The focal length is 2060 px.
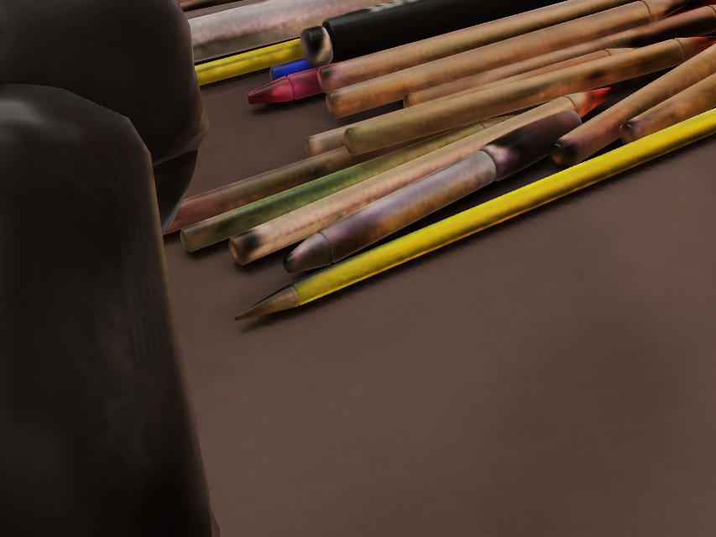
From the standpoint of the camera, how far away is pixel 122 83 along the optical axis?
1.165 feet

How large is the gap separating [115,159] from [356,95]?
0.940 feet

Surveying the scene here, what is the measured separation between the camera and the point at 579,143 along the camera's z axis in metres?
0.580

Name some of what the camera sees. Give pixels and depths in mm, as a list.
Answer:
- red-tipped wooden pencil (621, 65): 609 mm
- long yellow pencil (332, 280): 542 mm

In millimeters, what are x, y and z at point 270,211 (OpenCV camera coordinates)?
(-24, -16, 573)

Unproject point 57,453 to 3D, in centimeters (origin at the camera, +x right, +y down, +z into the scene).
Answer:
(-4.7, 2.9, 31.9)

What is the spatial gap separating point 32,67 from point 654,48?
31.4cm

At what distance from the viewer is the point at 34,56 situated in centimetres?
33.7

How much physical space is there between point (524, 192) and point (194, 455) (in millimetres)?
236

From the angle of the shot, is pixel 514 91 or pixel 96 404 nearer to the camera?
pixel 96 404

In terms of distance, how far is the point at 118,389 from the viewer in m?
0.323

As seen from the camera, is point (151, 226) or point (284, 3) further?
point (284, 3)

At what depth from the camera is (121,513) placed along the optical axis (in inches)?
12.82

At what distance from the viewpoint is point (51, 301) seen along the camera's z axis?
0.317 meters

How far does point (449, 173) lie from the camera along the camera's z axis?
1.870ft

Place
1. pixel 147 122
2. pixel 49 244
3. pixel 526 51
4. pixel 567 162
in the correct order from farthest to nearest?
pixel 526 51 → pixel 567 162 → pixel 147 122 → pixel 49 244

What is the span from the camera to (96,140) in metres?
0.325
